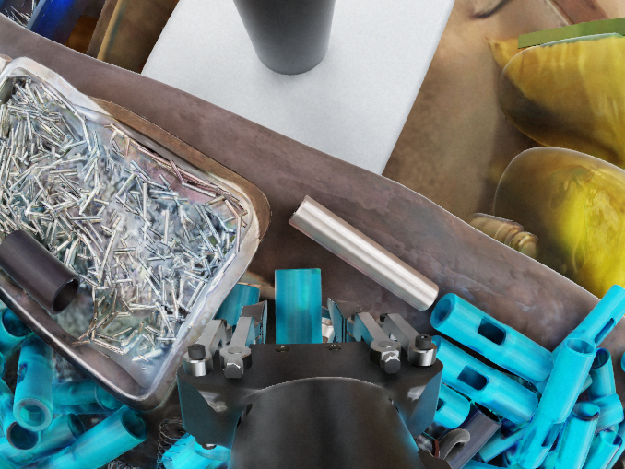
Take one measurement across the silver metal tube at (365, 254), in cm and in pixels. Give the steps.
True size ~ 2.1 cm
Edges: (356, 268), (374, 241)
Size in the image = sqrt((374 - 356)**2 + (268 - 241)**2) = 32 px
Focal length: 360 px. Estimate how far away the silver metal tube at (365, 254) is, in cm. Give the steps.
Depth = focal length * true size / size in the image = 360 * 2.1 / 32 = 23.6 cm
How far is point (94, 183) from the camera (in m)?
0.22
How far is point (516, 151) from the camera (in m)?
0.81
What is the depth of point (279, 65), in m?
0.54
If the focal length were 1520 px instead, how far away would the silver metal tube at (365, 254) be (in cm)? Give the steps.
Depth = focal length * true size / size in the image = 1520 * 2.1 / 32 = 99.8 cm
